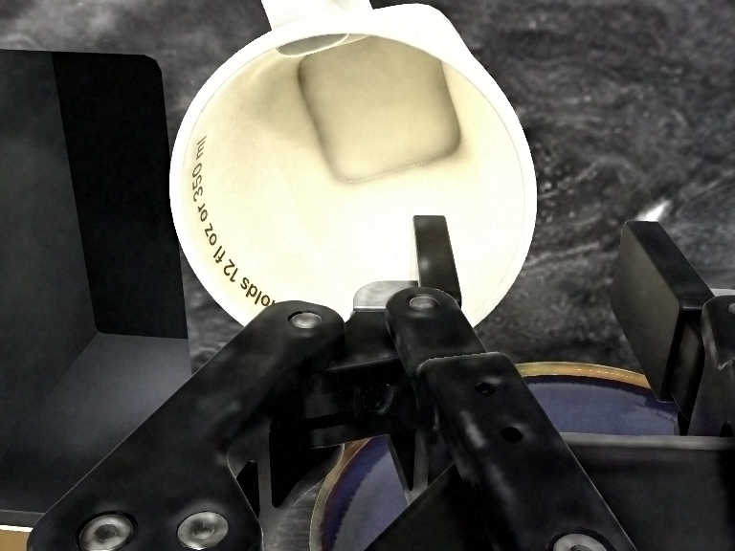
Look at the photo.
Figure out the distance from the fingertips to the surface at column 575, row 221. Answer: Around 147mm.
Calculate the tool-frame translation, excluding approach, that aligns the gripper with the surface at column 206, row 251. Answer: Left by 81mm / down by 16mm.
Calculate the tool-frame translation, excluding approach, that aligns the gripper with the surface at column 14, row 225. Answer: Left by 255mm / down by 111mm.
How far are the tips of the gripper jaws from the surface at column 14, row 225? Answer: Around 386mm.
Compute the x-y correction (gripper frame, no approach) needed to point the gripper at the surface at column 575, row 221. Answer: Right by 44mm / down by 47mm.
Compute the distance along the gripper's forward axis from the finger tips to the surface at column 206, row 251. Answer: Around 36mm.
